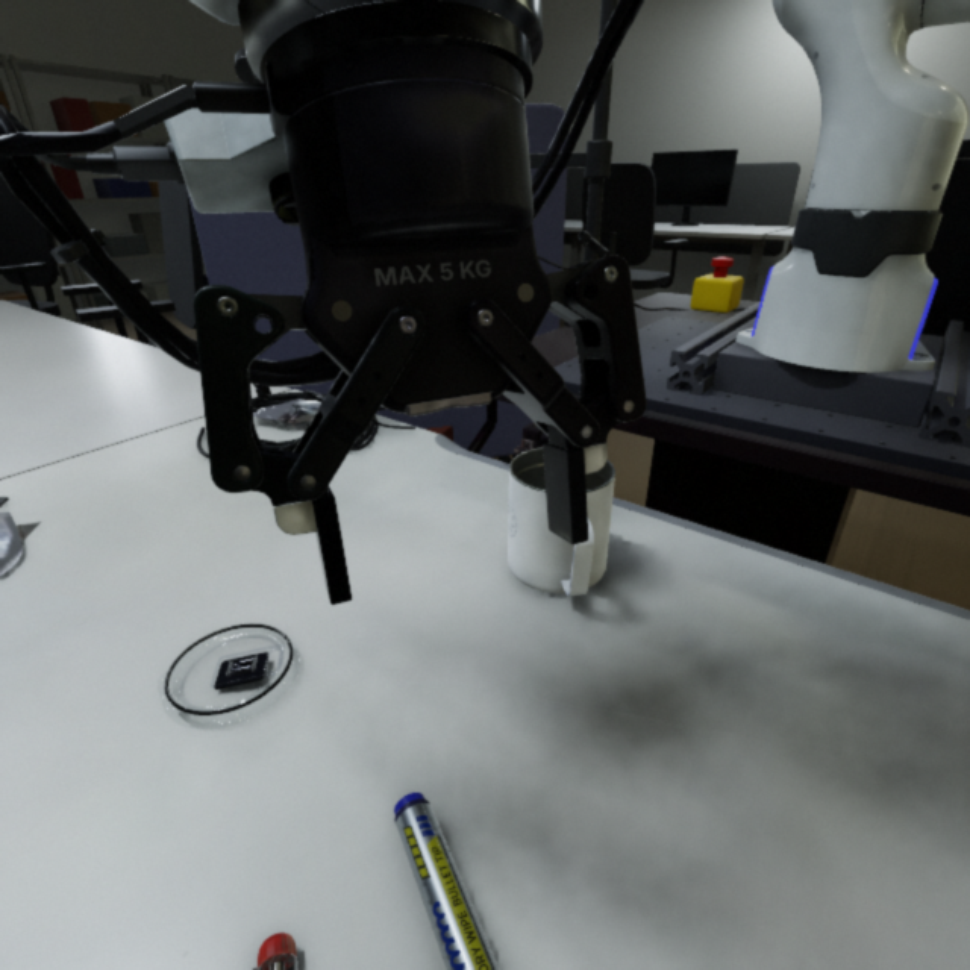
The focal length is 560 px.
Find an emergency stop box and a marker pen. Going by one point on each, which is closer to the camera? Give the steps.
Emergency stop box: at (713, 288), depth ≈ 105.6 cm
Marker pen: at (428, 866), depth ≈ 25.9 cm
Compare the depths: 25.9 < 105.6
Closer to the camera: marker pen
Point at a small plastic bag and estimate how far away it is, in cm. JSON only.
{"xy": [306, 408], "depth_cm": 78.9}
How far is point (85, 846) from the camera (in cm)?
28.7
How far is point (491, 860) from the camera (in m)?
0.279
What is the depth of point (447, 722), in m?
0.351
